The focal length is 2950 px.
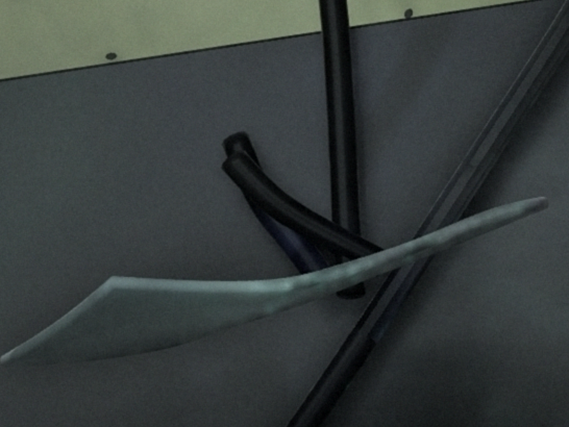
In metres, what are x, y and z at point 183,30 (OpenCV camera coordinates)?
(-0.058, -0.106, 1.714)

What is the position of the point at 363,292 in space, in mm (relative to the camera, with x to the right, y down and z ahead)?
(16, 16, 598)

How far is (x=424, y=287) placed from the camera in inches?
23.79

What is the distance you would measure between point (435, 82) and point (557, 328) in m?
0.060

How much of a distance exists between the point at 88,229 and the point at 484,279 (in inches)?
3.27

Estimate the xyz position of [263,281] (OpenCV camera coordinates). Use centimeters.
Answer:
(-0.4, 1.2, 51.1)

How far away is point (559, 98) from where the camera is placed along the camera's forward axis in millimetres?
617

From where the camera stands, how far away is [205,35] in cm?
171.2

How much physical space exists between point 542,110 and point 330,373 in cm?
7.4

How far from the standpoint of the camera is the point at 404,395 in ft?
1.957

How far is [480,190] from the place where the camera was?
0.611 meters

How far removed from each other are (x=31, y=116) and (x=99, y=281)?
1.60 inches

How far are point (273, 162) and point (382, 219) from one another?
26 millimetres

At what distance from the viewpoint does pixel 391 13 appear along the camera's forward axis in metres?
1.707

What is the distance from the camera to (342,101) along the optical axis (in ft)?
2.005

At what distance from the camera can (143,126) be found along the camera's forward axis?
2.040 ft

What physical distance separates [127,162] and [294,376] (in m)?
0.059

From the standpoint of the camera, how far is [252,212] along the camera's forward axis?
2.011 ft
